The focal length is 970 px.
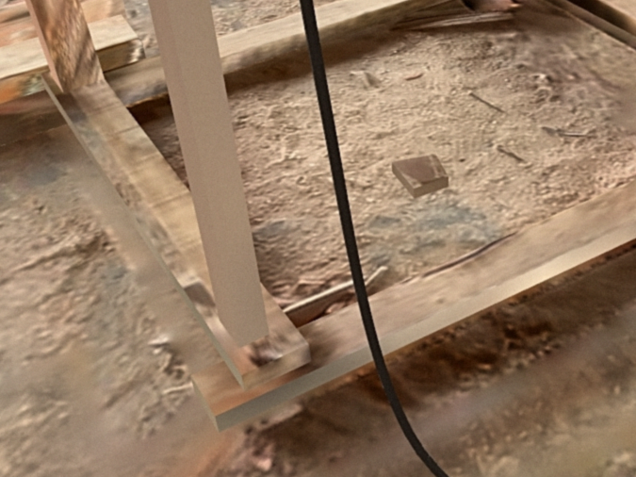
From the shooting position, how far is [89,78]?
114.4 cm

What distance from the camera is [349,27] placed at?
1.27 metres

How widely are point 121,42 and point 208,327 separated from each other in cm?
54.6

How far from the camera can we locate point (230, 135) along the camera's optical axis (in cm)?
67.4

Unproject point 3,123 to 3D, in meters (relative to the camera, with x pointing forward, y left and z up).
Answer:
(1.135, 0.362, 0.132)

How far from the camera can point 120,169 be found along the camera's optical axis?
100.6 centimetres

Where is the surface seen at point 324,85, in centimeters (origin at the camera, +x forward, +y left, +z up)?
(57.4, -0.4, 9.0)

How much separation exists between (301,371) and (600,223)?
1.063 feet

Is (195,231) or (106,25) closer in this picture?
(195,231)

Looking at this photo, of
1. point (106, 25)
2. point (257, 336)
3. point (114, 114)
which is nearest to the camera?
point (257, 336)

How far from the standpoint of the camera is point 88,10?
1.31 meters

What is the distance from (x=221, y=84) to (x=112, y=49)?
0.61 m

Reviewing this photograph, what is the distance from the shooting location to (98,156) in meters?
1.03

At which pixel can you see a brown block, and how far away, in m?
(412, 174), 1.004 m

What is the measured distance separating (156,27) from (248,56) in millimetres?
592

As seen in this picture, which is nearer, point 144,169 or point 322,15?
point 144,169

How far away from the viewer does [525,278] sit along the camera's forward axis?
2.841 feet

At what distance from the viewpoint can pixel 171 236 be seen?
91.3cm
